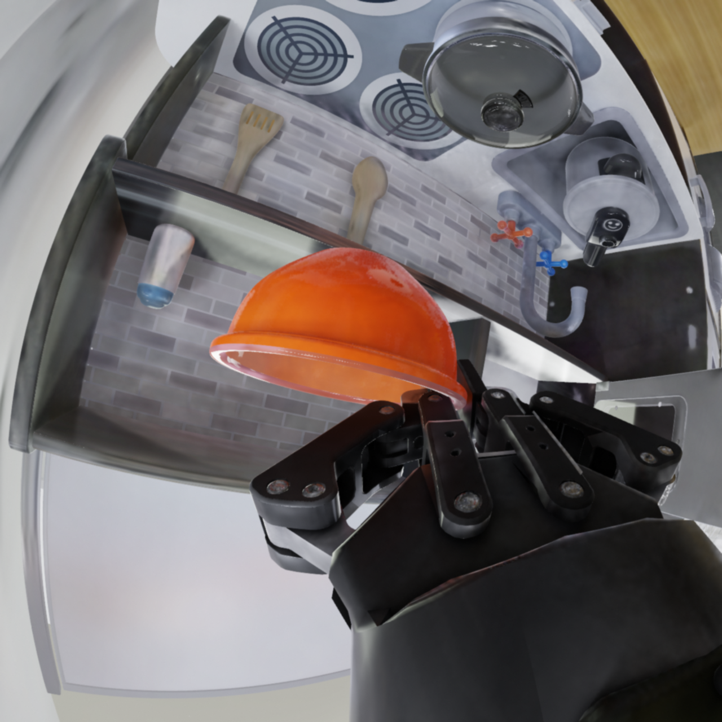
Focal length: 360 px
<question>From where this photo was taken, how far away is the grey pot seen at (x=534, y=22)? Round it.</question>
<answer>0.15 meters</answer>
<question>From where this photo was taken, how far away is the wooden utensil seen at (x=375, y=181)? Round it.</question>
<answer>0.37 meters</answer>
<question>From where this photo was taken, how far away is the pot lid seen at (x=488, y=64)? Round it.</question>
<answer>0.17 meters</answer>
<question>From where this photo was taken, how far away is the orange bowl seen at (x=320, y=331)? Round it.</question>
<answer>0.11 meters</answer>
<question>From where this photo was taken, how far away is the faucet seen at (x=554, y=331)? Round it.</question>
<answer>0.41 meters</answer>
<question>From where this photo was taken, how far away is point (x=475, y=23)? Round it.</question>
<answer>0.16 meters</answer>
